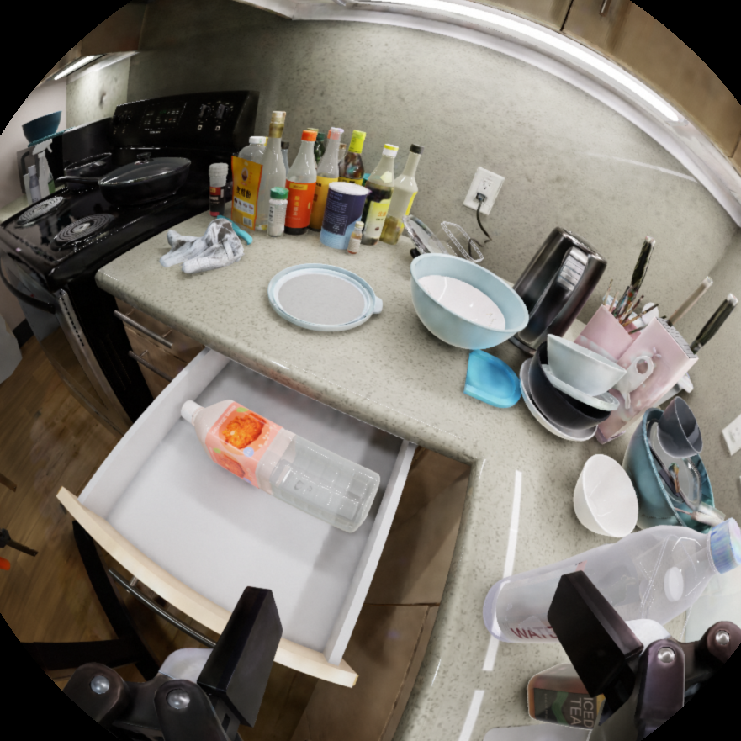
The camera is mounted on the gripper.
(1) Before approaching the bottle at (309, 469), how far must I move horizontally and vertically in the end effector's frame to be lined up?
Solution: Left 0.100 metres and down 0.069 metres.
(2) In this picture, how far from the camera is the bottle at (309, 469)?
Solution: About 0.362 metres.
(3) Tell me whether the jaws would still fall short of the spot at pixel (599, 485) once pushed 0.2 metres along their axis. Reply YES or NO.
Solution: YES.
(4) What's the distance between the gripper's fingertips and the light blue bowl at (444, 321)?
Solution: About 0.392 metres.
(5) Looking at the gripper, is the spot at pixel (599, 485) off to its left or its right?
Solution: Right.
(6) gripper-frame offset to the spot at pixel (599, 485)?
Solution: Right 0.324 metres, down 0.123 metres and forward 0.281 metres.
